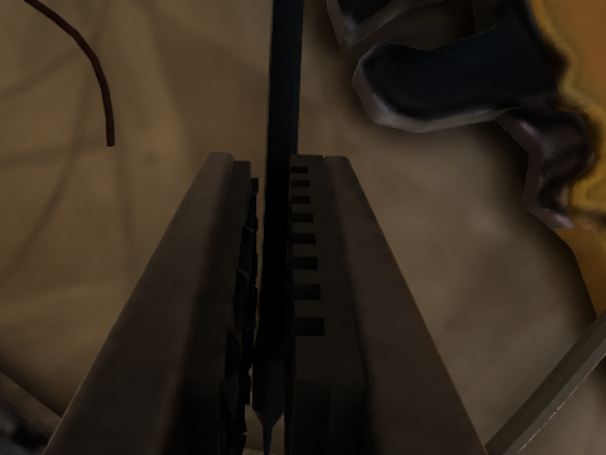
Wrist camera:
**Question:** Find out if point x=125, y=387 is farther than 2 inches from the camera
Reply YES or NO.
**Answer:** NO

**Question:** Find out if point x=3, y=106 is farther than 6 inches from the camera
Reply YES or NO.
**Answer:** NO

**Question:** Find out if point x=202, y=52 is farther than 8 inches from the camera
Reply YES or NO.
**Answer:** NO

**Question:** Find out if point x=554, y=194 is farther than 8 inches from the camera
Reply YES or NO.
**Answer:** NO

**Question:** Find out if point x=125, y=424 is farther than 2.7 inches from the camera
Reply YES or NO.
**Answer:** NO

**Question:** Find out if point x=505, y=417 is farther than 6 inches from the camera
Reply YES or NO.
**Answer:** NO

